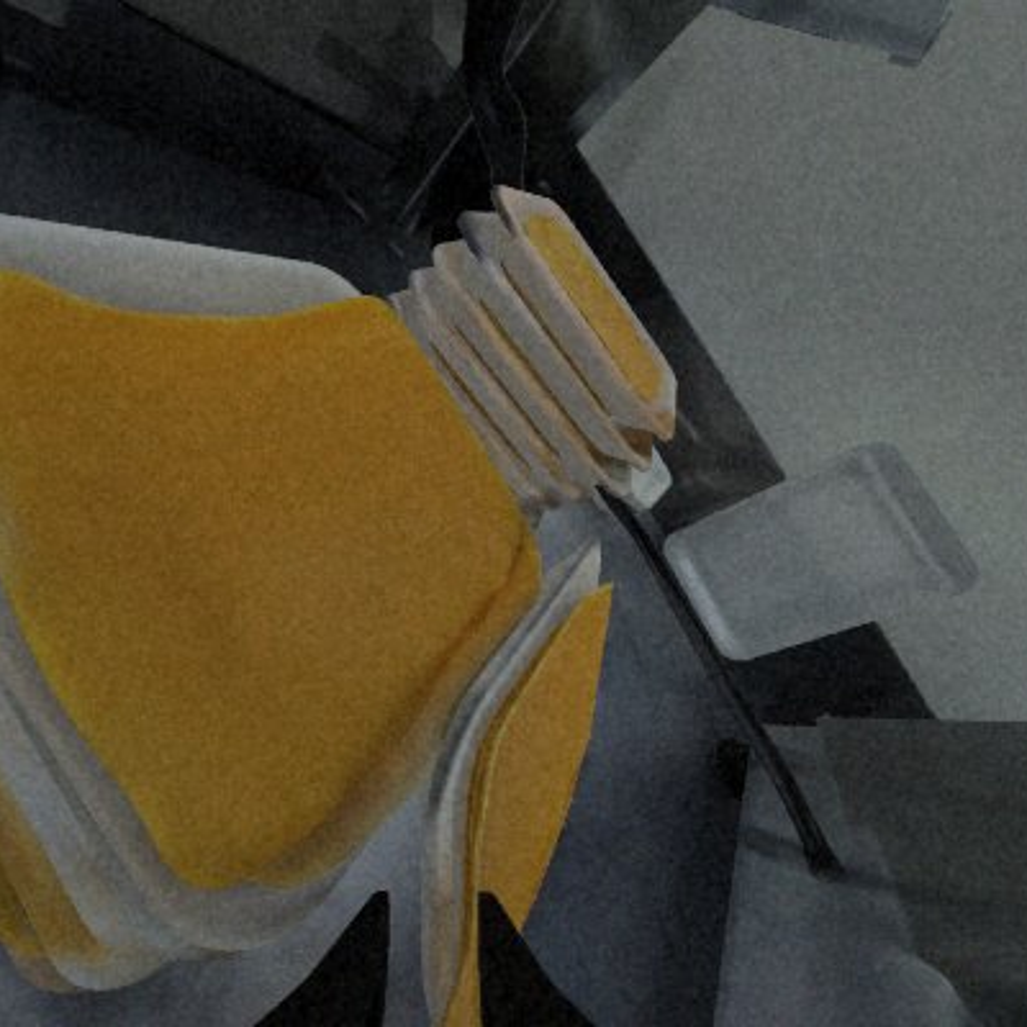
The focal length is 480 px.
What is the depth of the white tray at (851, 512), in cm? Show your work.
True size ≈ 14.3 cm
Edges: (783, 480), (852, 628)
Apparent size = √((852 − 783)² + (628 − 480)²) = 163 px
Depth = focal length × true size ÷ apparent size = 480 × 14.3 ÷ 163 = 42.1 cm
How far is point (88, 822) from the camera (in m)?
0.071
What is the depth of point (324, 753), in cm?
8.4
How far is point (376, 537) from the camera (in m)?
0.125
